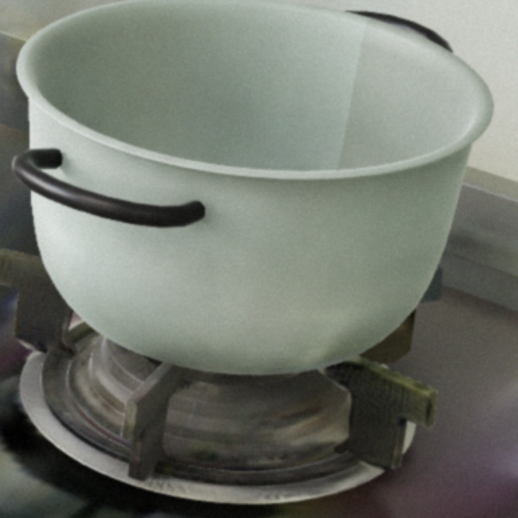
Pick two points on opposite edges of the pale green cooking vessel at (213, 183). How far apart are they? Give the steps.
Actual span ≈ 21.4 cm
Edges: (14, 175), (458, 195)
Apparent span = √((458 - 14)² + (195 - 175)²) = 444 px
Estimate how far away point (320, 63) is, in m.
1.022
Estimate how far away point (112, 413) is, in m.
0.975
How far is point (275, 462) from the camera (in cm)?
95.0
